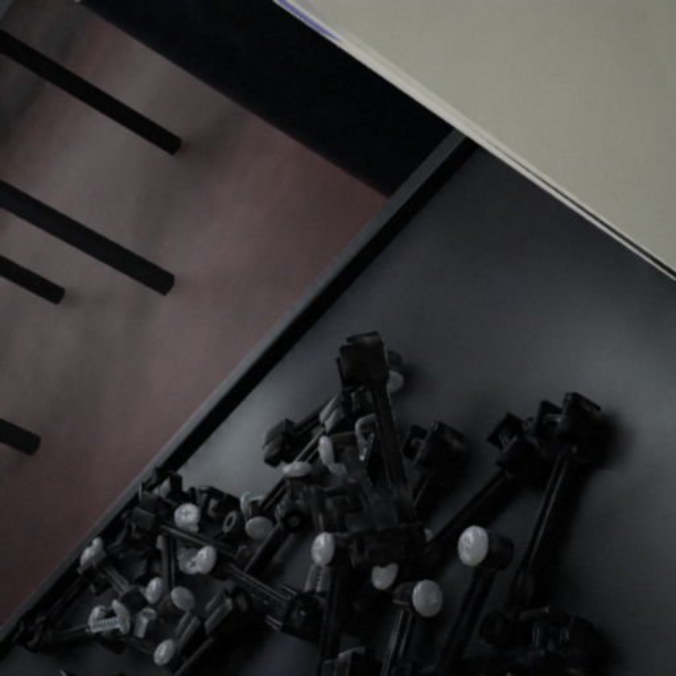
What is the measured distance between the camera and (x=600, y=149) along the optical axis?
19.6 centimetres

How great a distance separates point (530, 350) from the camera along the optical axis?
268mm

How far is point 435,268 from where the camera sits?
32.0cm

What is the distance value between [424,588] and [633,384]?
0.191 ft

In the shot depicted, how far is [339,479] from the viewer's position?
0.310m

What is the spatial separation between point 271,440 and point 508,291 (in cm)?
8.0

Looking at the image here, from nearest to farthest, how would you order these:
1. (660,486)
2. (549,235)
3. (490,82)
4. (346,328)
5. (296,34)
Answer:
(490,82) → (660,486) → (549,235) → (346,328) → (296,34)

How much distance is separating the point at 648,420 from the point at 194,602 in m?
0.162

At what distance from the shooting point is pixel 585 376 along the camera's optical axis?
0.248 metres

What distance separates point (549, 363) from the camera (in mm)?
260

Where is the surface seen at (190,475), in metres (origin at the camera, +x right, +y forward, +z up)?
(-0.046, 0.387, -0.043)

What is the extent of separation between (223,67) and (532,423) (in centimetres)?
44.7

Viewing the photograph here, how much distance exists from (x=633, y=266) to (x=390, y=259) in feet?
0.334

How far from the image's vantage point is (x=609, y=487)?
0.228 meters

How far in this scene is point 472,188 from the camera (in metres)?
0.323

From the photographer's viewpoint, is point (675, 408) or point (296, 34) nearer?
point (675, 408)

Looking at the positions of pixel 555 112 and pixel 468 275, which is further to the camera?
pixel 468 275

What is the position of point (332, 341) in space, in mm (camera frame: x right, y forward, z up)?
(-2, 349, -1)

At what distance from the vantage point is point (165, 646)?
324mm

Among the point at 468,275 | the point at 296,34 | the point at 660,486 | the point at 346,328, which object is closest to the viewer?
the point at 660,486

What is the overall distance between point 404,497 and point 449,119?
96mm

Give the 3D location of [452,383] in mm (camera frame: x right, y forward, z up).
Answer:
(26, 288, -11)
